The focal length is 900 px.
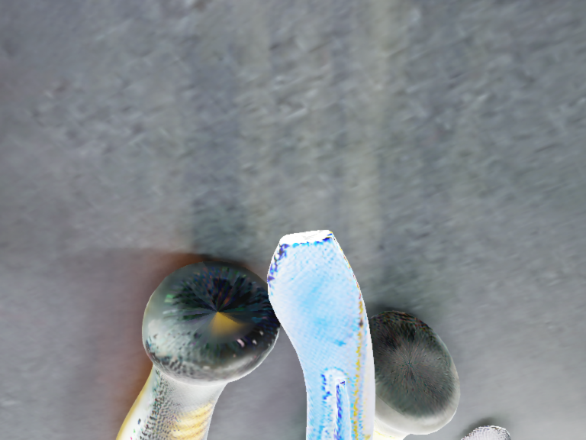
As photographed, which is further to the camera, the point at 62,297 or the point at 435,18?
the point at 62,297

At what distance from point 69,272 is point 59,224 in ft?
0.037

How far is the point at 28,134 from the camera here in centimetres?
11.9

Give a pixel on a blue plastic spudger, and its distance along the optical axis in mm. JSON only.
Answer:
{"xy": [335, 409], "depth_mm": 84}

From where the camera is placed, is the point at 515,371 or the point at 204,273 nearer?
the point at 204,273

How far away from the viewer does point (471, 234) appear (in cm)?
13.6

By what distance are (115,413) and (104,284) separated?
0.041 meters

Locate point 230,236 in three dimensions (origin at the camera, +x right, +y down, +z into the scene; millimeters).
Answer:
(-9, 2, 136)

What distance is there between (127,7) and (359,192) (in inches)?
1.68

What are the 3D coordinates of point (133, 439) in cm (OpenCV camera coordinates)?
(-2.7, 3.8, 15.5)

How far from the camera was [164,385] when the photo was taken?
5.49 inches

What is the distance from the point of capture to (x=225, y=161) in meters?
0.124

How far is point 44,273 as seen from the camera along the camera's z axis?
0.142 metres

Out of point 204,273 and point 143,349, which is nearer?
point 204,273

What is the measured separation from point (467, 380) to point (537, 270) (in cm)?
3.3

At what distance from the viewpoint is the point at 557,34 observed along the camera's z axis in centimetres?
10.9

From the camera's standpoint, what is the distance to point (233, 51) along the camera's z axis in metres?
0.110

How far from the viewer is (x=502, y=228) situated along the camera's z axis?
0.135 metres
